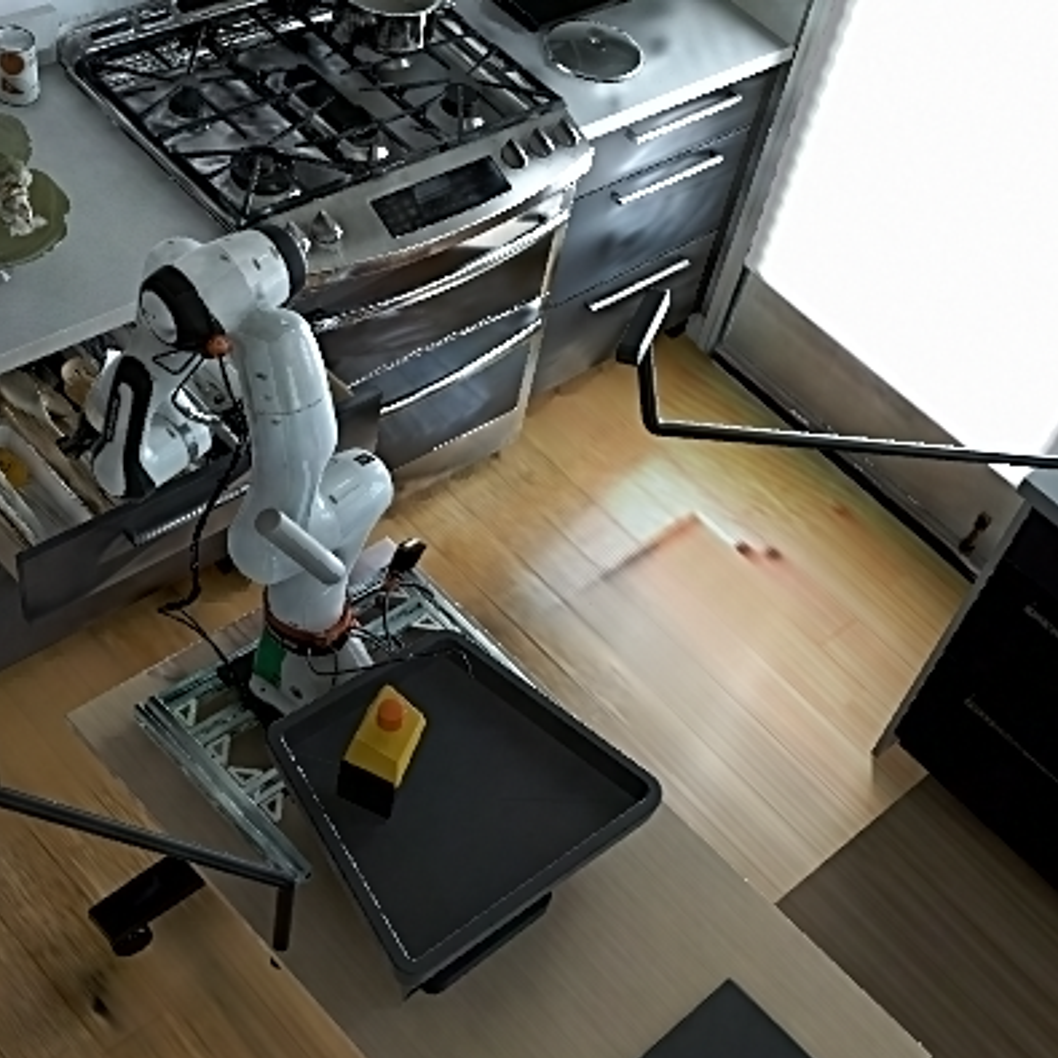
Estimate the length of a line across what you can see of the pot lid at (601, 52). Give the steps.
Actual size ≈ 21.7 cm
Opposite edges: (544, 38), (645, 64)
Size in pixels = √((645 - 544)² + (64 - 38)²) = 104 px
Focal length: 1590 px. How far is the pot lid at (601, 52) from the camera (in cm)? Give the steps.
Distance = focal length × actual size / size in pixels = 1590 × 21.7 / 104 = 331.8 cm
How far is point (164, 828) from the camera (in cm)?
224.4
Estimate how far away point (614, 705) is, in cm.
348.0
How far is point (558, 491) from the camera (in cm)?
382.6
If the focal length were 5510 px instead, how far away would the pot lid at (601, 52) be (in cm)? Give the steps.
Distance = focal length × actual size / size in pixels = 5510 × 21.7 / 104 = 1149.7 cm
